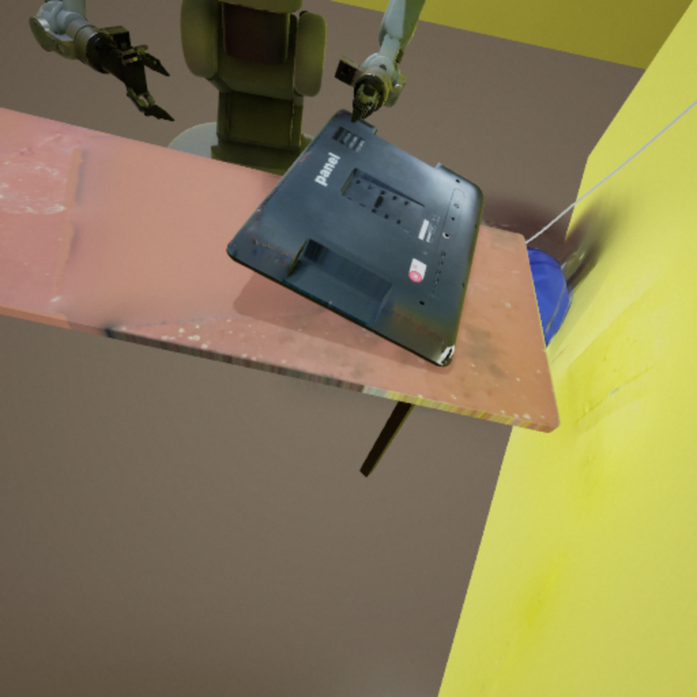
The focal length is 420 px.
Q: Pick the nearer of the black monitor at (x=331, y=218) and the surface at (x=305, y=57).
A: Weighing the black monitor at (x=331, y=218) against the surface at (x=305, y=57) for camera distance, the nearer is the black monitor at (x=331, y=218).
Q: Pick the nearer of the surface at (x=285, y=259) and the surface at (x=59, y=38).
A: Weighing the surface at (x=285, y=259) against the surface at (x=59, y=38) for camera distance, the nearer is the surface at (x=285, y=259).
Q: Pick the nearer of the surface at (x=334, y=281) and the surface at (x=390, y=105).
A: Weighing the surface at (x=334, y=281) against the surface at (x=390, y=105) for camera distance, the nearer is the surface at (x=334, y=281).
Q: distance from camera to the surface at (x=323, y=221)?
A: The surface at (x=323, y=221) has a depth from the camera of 60.0 cm.
